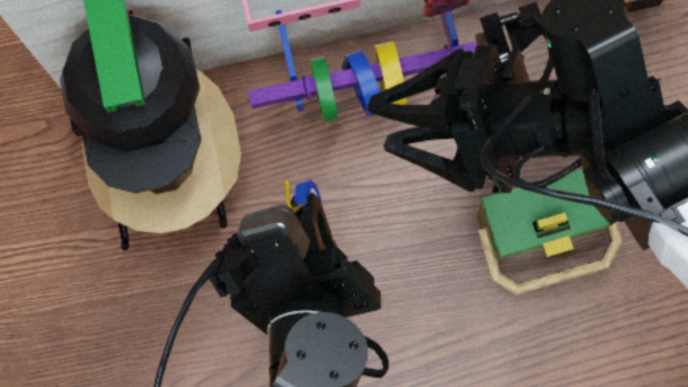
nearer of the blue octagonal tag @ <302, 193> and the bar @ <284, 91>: the blue octagonal tag
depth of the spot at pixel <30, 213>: 1.35 meters
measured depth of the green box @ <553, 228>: 1.26 meters
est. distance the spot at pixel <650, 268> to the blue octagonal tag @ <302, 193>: 0.42 meters
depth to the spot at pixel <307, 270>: 0.98 meters
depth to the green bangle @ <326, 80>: 1.24 meters
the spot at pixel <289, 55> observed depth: 1.25 meters
